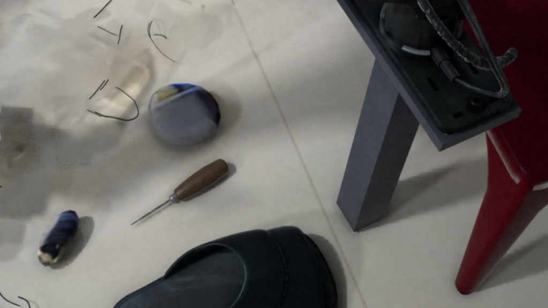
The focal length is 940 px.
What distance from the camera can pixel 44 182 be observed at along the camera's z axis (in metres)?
1.129

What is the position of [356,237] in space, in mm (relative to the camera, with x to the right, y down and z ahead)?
(98, 100, 1119)

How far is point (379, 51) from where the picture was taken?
2.672 ft

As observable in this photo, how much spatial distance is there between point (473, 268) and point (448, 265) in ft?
0.211

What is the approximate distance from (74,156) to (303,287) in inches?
13.20

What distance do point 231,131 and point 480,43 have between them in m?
0.526

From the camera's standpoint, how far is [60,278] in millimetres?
1070

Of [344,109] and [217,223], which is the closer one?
[217,223]

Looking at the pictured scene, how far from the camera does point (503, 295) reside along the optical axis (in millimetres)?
1094

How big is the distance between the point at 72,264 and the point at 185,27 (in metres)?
0.363

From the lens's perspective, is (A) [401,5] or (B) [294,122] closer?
(A) [401,5]

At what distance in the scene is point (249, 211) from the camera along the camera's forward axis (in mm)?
1127

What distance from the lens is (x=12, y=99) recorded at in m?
1.183

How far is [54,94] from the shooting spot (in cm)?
119.0

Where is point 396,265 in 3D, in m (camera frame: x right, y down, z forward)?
(0.143, 0.131, 1.104)

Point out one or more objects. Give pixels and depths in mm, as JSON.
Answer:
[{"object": "awl", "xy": [210, 171], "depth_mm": 1124}]

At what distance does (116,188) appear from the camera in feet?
3.710

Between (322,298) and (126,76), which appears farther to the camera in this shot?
(126,76)
